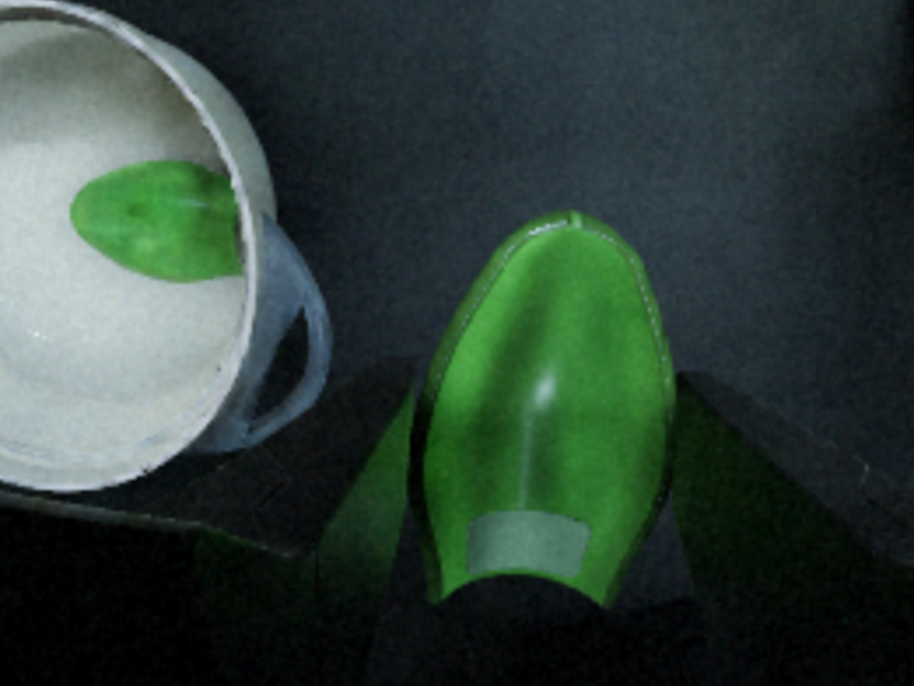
**For the green leaf at 551,351, is its width over 5 centimetres?
Options: No | Yes**
No

**Find the distance between the green leaf at 551,351 and the camera.
Options: 11.2 centimetres | 5.8 centimetres**
11.2 centimetres

